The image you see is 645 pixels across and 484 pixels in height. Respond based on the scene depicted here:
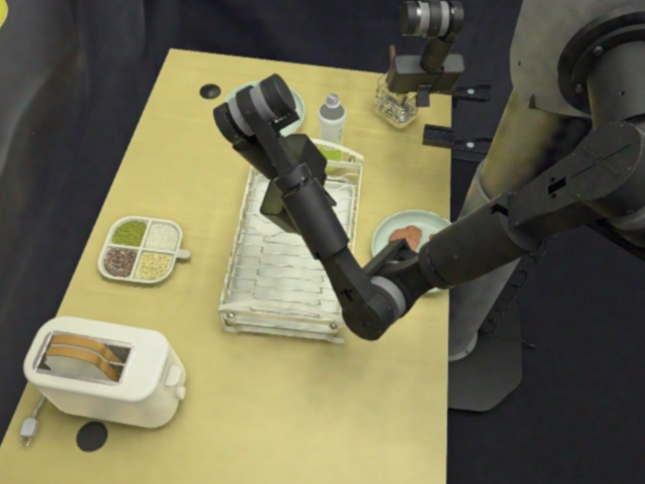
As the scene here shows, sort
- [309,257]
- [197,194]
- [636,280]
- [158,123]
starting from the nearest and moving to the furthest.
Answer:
1. [309,257]
2. [197,194]
3. [158,123]
4. [636,280]

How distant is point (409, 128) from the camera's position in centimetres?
146.4

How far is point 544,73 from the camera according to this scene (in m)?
0.883

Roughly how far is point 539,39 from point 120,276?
2.923ft

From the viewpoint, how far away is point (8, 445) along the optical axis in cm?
103.7

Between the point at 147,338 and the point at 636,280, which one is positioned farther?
the point at 636,280

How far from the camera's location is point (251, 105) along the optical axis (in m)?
0.775

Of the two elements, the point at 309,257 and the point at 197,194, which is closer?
the point at 309,257

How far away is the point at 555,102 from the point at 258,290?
65.7 cm

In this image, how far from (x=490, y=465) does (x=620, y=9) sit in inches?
55.58

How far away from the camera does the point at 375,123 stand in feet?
4.824

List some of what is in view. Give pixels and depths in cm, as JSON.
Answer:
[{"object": "wire utensil basket", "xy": [383, 110], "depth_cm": 148.4}, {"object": "bread slice", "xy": [109, 356], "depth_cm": 95.7}, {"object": "white divided tray", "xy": [146, 252], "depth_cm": 123.8}, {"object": "white dish rack", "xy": [339, 322], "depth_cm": 108.8}, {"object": "white toaster", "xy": [153, 403], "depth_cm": 95.9}]

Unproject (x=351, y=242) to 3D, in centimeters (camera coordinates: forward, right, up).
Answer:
(127.9, 6.3, -0.1)

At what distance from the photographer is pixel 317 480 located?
3.323 ft

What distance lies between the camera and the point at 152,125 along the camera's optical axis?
4.756 ft

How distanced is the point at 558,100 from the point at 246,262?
67.6 cm

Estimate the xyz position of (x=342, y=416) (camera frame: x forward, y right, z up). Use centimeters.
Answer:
(107.4, 3.7, -32.2)

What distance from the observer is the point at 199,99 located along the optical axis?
4.923 feet
